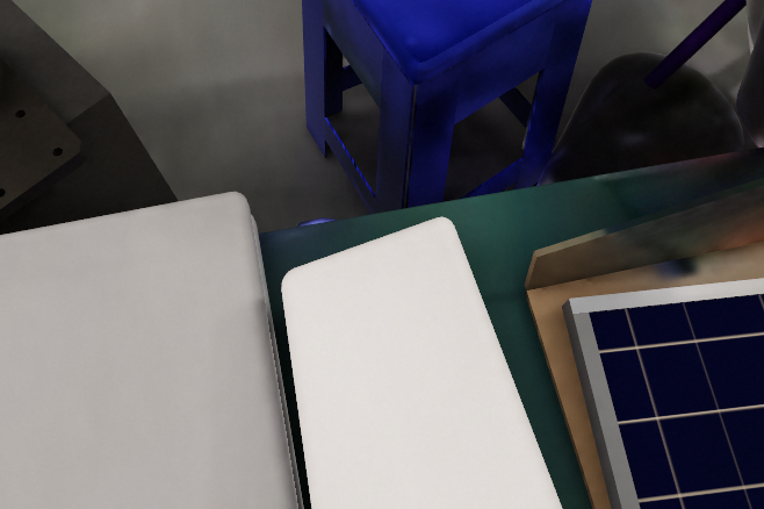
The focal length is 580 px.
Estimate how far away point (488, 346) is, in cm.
25.4
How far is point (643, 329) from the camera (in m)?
0.305
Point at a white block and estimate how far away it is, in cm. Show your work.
Location: (456, 450)
Edge pixels: (304, 450), (511, 377)
Size in the image = sqrt((511 - 304)**2 + (450 - 377)**2) = 219 px
True size ~ 9.2 cm
Depth = focal length * true size / size in the image = 580 * 9.2 / 219 = 24.4 cm
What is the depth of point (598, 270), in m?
0.322
